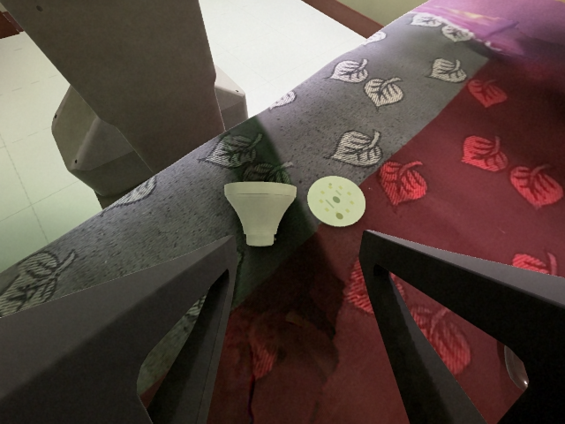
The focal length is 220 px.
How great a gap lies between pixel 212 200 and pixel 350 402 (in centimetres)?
18.9

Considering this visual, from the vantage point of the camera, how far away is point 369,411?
0.145 meters

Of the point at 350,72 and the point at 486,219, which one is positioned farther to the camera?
the point at 350,72

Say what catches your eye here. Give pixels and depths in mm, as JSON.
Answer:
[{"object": "pale green disc", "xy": [333, 210], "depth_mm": 208}]

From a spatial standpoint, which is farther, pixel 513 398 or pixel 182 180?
pixel 182 180

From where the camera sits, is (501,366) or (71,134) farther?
(71,134)

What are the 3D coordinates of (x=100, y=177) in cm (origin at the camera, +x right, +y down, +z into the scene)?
(-44.1, -8.2, 53.8)

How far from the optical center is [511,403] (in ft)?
0.491

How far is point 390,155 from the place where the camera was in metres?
0.241

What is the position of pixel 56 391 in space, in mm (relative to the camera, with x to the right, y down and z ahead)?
(-22, 18, 22)

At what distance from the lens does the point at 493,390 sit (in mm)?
152

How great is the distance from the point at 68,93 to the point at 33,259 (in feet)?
1.885

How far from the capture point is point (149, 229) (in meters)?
0.200

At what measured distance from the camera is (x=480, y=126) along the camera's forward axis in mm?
266

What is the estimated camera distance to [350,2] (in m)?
1.443

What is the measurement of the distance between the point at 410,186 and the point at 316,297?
146 mm

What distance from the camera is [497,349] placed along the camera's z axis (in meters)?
0.163

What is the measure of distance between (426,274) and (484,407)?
7.12 inches
